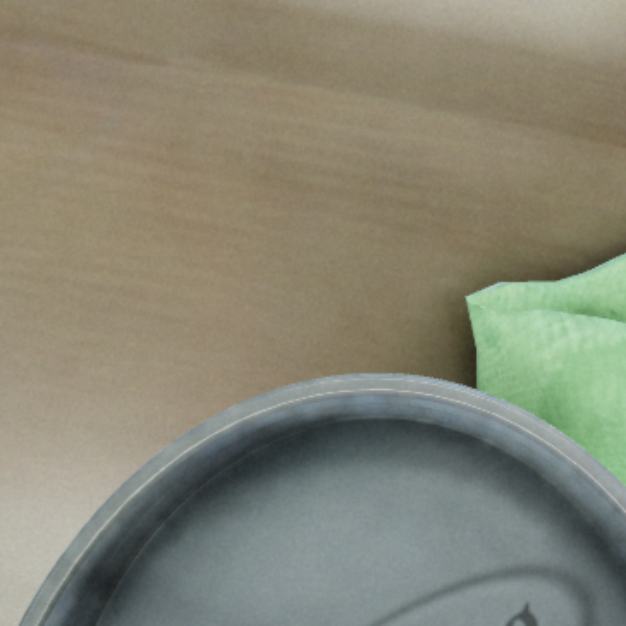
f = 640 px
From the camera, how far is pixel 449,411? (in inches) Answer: 2.7 inches
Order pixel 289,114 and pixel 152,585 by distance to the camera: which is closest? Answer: pixel 152,585
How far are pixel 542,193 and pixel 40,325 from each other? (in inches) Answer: 5.2 inches
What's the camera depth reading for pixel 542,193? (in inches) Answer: 6.2 inches
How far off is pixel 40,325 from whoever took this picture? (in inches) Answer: 6.9 inches
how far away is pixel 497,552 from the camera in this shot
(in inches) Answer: 2.7 inches
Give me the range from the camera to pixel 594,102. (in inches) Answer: 6.3 inches
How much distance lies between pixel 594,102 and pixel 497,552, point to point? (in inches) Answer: 5.3 inches
